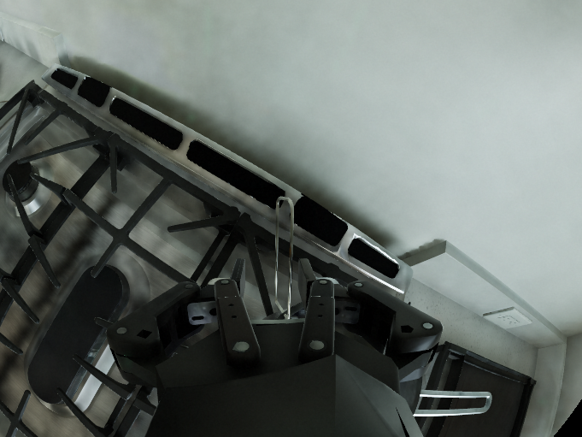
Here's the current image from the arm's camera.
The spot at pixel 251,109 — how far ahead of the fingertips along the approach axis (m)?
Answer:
Around 0.143 m.
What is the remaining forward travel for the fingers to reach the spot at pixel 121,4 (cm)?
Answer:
Around 9.9 cm.
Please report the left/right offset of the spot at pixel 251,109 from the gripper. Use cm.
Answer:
2.2 cm left.
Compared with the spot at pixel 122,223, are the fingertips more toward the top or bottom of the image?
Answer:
Bottom.
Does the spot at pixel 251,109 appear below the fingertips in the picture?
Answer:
No.
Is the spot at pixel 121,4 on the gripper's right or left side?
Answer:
Left.
